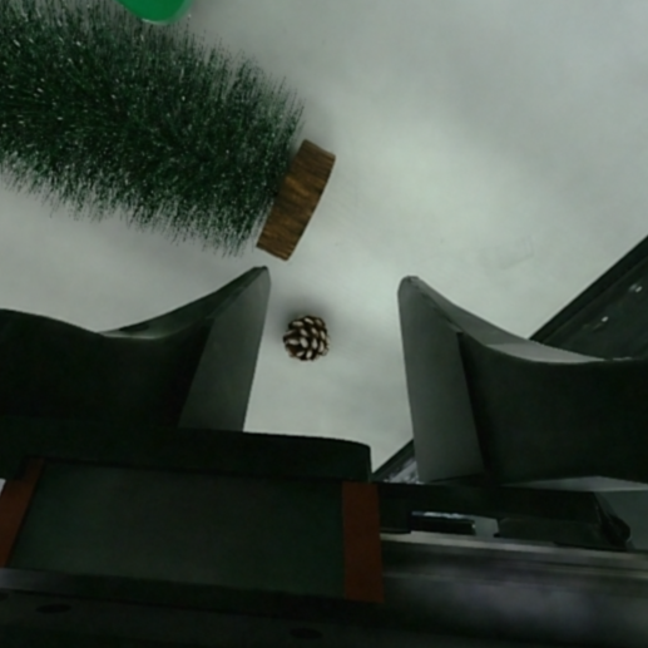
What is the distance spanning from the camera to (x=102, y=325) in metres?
0.311

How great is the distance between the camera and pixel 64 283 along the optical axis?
0.287 metres

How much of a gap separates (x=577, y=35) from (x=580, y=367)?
251 millimetres

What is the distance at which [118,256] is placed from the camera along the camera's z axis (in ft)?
0.893

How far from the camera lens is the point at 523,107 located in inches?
8.50

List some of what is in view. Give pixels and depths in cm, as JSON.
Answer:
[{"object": "brown pine cone ornament", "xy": [307, 331], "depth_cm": 28.8}]

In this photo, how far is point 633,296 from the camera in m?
0.294

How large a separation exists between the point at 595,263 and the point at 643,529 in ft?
1.486

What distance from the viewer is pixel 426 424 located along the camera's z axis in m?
0.111

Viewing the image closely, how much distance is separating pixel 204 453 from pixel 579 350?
38.5 centimetres

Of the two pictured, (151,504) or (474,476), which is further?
(474,476)

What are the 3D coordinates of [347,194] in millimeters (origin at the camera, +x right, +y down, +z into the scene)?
(16, -94, 246)

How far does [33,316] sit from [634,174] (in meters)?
0.332

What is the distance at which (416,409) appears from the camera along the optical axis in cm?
12.2

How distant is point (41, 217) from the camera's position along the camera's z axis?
0.253 m

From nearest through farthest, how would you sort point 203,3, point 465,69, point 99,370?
point 99,370 → point 203,3 → point 465,69

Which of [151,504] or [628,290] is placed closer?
[151,504]

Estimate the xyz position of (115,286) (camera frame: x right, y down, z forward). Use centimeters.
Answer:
(-18.0, -3.3, 28.8)
